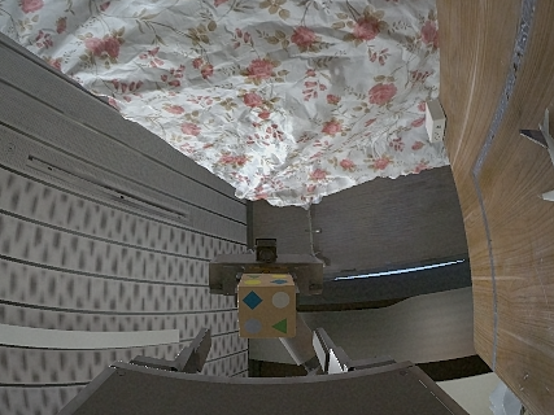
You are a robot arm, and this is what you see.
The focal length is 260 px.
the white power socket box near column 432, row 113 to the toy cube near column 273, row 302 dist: 71.1 cm
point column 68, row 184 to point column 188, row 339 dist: 122.8 cm
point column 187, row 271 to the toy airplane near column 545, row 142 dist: 183.6 cm
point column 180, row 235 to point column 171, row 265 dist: 22.2 cm
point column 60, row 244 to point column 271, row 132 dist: 110.0 cm
